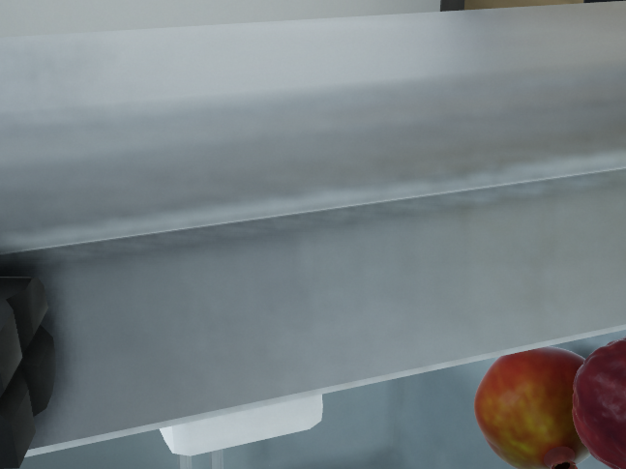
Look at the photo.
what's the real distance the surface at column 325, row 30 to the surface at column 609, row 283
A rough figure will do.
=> 11 centimetres
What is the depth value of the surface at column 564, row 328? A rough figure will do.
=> 15 centimetres
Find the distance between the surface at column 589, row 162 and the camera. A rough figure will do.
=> 13 centimetres
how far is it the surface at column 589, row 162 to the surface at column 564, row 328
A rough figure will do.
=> 4 centimetres
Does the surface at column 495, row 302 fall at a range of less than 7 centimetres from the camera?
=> nope
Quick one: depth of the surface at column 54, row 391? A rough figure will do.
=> 12 centimetres
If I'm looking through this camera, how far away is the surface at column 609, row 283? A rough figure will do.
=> 15 centimetres
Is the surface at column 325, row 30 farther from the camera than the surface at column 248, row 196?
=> yep
